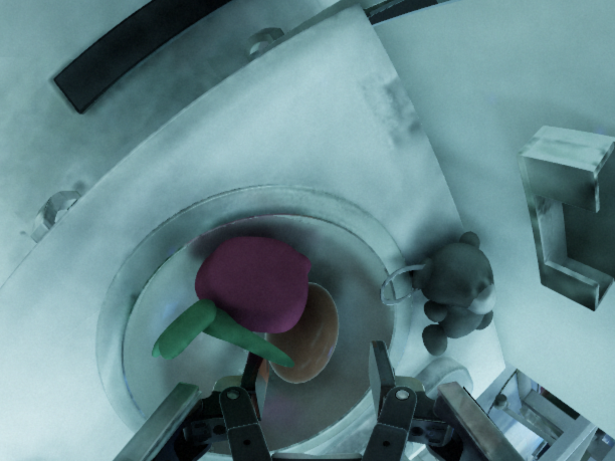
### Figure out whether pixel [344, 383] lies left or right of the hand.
right

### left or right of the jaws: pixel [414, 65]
right

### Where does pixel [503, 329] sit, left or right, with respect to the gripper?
right

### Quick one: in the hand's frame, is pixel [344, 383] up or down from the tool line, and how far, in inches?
1.7 inches down

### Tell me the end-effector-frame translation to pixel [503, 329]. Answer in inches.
5.6 inches right, then 1.2 inches down, then 2.4 inches forward

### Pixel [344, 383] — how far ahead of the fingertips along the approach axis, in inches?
about 0.9 inches

